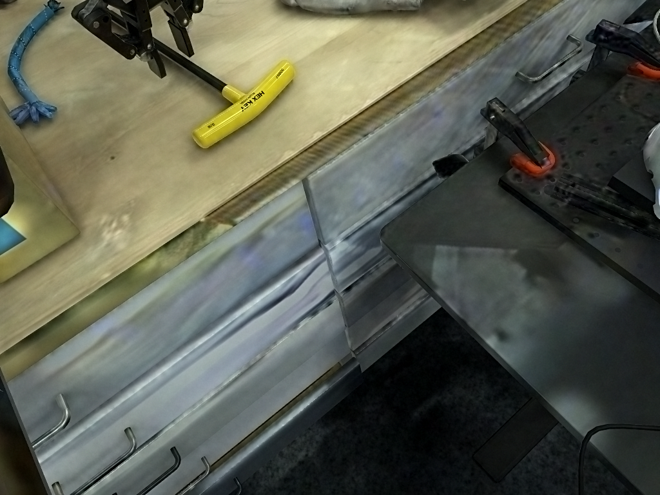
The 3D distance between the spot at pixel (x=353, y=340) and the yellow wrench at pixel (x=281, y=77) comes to 58.9cm.
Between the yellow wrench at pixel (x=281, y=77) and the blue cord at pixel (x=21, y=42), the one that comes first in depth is the yellow wrench.
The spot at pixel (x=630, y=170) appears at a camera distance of 50.5cm.
